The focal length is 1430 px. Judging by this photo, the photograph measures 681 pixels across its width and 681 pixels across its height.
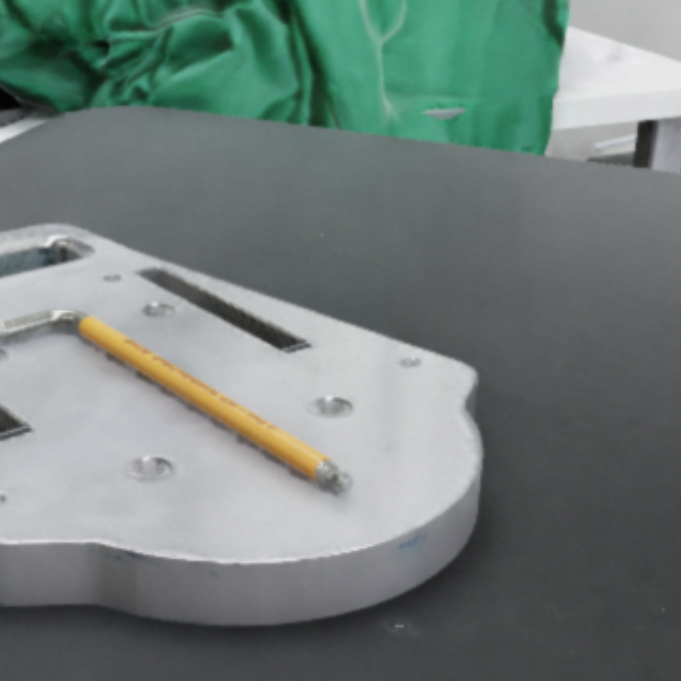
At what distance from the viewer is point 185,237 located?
2.183ft

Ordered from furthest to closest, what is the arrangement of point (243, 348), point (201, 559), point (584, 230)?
point (584, 230)
point (243, 348)
point (201, 559)

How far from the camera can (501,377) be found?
53.5 centimetres

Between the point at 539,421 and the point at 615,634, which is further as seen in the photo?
the point at 539,421

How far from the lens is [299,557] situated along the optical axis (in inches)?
14.75

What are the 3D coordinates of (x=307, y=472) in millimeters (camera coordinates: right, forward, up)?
(-10, 411, -38)

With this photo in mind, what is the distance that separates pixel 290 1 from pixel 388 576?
609 mm

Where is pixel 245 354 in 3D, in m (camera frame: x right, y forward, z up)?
(-0.033, 0.493, -0.005)

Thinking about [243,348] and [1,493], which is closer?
[1,493]

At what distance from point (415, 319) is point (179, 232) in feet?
0.47

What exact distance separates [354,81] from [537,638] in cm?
58.6

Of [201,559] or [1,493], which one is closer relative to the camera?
[201,559]

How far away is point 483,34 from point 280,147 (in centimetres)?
28.3

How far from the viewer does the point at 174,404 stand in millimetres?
455

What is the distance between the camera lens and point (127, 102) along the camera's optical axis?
896mm

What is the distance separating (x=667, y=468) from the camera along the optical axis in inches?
18.65

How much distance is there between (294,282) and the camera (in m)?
0.62

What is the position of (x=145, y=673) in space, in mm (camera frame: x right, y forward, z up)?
(-49, 360, -85)

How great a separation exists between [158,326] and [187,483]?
11.7 centimetres

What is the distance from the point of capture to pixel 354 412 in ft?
1.49

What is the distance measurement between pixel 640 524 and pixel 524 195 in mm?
331

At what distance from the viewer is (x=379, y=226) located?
690mm

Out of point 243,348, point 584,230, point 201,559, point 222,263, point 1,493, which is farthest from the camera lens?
point 584,230
